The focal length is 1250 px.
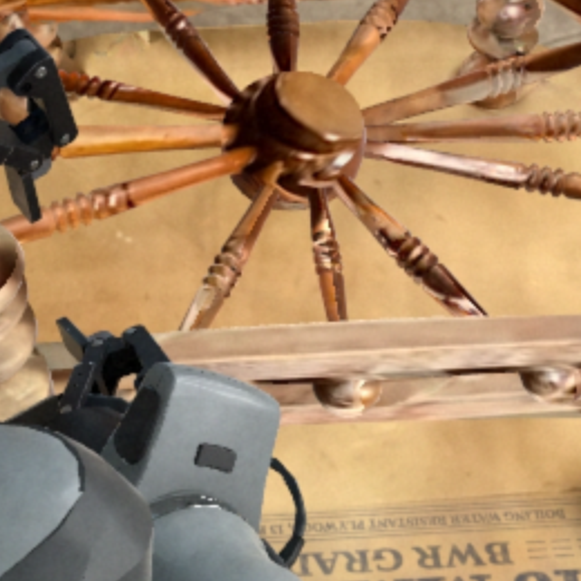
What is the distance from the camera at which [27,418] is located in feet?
2.06

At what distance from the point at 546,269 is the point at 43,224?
0.49 m

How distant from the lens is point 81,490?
38.5cm

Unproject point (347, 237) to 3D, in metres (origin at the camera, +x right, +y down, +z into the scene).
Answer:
(0.052, -0.048, 1.138)

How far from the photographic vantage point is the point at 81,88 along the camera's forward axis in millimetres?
933

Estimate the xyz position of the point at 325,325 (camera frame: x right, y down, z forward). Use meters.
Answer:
(0.021, 0.021, 0.771)

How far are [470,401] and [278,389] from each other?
0.410ft

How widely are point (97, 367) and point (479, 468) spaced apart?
458 mm

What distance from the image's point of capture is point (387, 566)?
96.6cm

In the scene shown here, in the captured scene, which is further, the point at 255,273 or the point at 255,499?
the point at 255,273

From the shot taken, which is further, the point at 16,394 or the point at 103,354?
the point at 16,394

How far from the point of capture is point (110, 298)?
1.09m

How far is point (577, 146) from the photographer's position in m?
1.21

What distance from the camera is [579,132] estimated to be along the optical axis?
93.7 cm

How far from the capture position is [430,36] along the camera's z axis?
1.29m

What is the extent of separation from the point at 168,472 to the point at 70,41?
2.742ft

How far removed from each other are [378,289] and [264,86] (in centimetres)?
26.0

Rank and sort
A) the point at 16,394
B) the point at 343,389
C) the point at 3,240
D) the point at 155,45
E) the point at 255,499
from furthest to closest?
1. the point at 155,45
2. the point at 343,389
3. the point at 16,394
4. the point at 3,240
5. the point at 255,499

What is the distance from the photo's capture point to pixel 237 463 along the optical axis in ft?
1.77

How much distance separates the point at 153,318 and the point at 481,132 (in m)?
0.33

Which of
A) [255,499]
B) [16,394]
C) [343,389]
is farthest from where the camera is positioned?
[343,389]

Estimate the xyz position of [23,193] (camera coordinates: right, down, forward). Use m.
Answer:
(-0.132, -0.048, 0.611)
